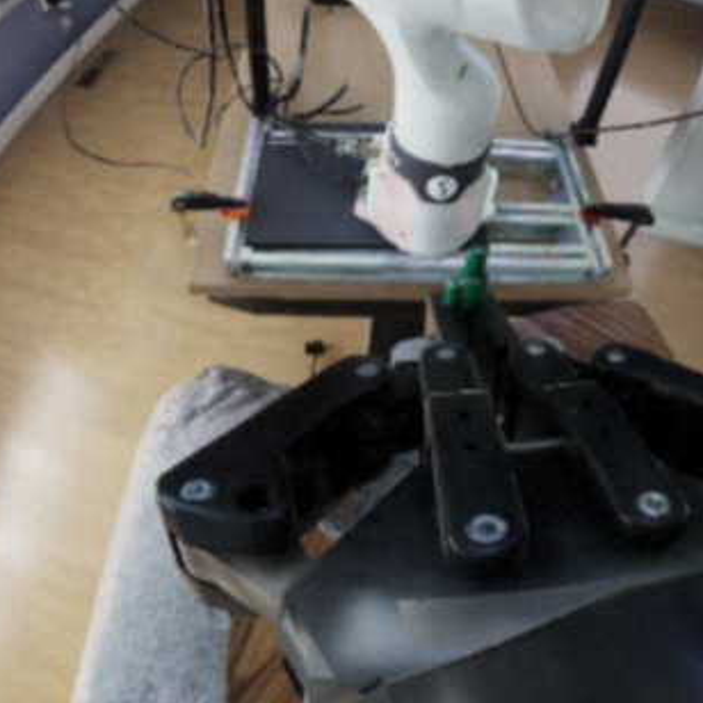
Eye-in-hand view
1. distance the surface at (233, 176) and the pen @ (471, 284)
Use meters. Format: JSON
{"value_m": 0.71}
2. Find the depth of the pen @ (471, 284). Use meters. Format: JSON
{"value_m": 0.15}
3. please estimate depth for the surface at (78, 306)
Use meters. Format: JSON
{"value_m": 1.52}
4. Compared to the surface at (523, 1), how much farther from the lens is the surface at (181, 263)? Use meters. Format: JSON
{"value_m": 1.25}
